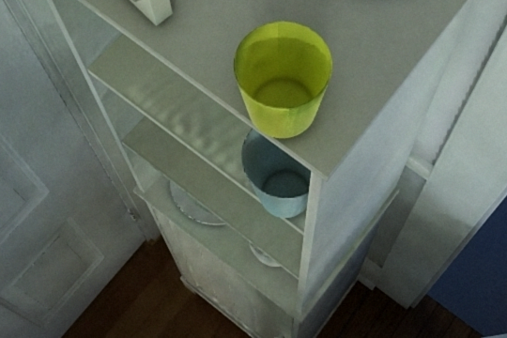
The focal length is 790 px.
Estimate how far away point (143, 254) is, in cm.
222.9
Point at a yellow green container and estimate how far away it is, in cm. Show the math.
Location: (288, 58)
Edge pixels: (267, 23), (306, 128)
Apparent span = √((306 - 267)² + (128 - 23)²) = 112 px
Real span ≈ 9.6 cm
Depth = focal length × real span / apparent span = 790 × 9.6 / 112 = 67.7 cm
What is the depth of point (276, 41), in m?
0.66
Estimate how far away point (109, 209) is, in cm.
187.4
